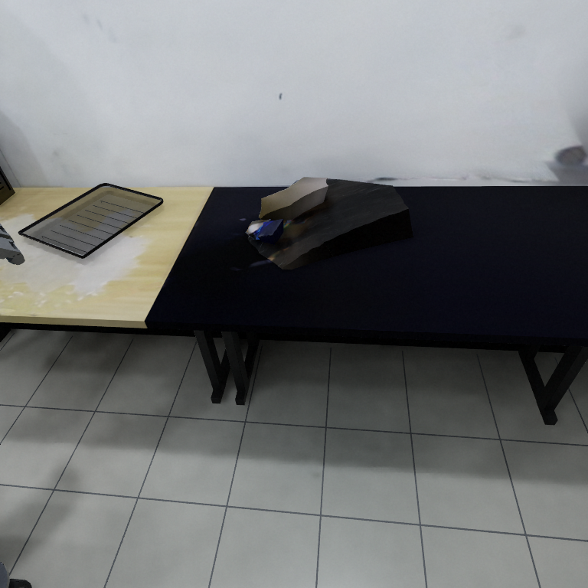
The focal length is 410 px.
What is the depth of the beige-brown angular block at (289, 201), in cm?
105.2
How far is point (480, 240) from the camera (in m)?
1.052
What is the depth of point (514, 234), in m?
1.062
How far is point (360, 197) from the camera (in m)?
1.074
